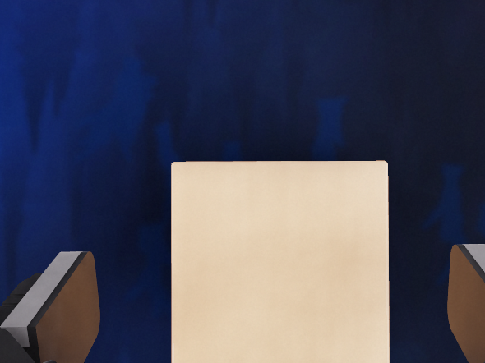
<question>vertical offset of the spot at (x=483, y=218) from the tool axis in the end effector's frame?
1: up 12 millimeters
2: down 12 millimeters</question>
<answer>2</answer>
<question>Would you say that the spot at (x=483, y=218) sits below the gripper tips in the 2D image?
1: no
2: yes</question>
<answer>1</answer>
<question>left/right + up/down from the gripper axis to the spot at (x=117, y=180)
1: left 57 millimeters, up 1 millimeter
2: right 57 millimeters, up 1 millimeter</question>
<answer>1</answer>
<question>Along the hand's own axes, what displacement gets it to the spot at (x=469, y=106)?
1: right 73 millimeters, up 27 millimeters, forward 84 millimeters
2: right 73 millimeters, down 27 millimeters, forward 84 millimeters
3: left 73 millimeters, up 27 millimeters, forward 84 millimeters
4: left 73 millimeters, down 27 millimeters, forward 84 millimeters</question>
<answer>1</answer>
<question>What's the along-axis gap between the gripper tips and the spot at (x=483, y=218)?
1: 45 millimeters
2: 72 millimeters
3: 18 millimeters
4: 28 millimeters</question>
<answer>2</answer>
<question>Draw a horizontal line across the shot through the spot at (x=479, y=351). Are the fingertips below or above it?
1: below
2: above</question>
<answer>2</answer>
